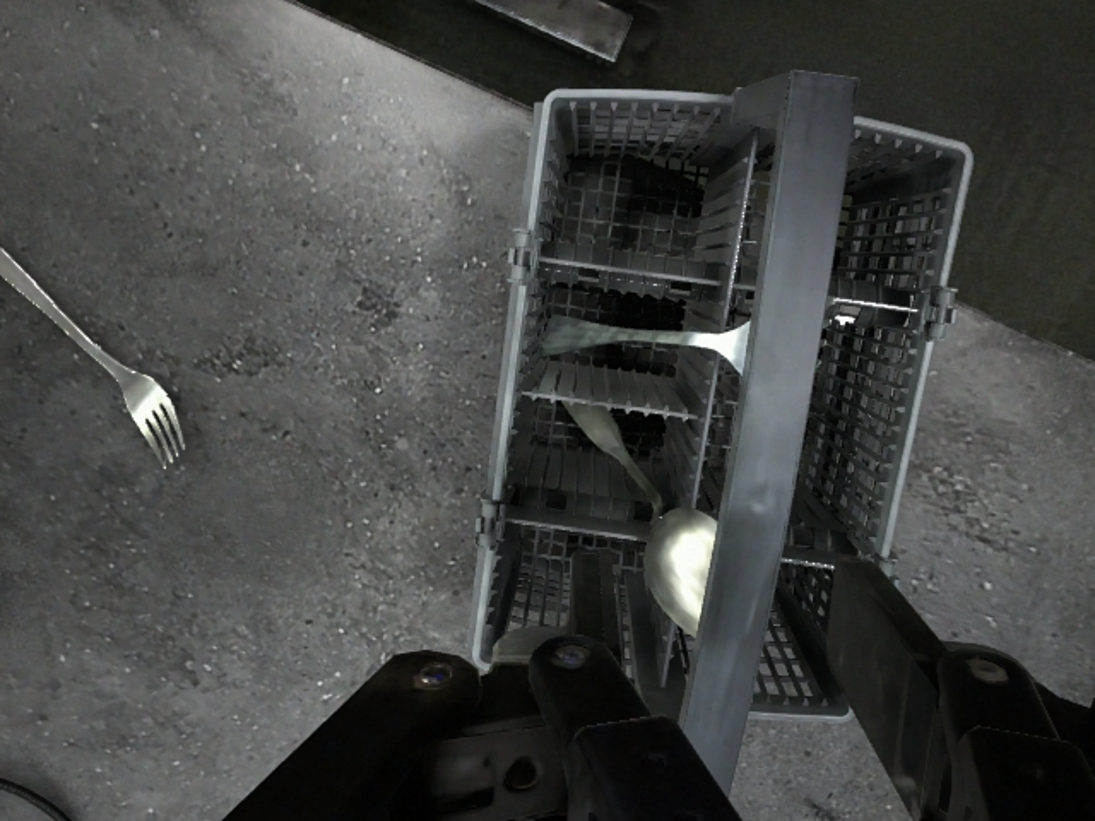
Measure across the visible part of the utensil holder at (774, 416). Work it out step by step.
Real size ≈ 15.2 cm
Opposite edges: (496, 400), (911, 452)
Size in the image = √((911 − 496)² + (452 − 400)²) = 418 px
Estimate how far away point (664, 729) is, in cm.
9.5
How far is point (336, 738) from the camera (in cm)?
9.9
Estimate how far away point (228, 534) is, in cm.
45.5
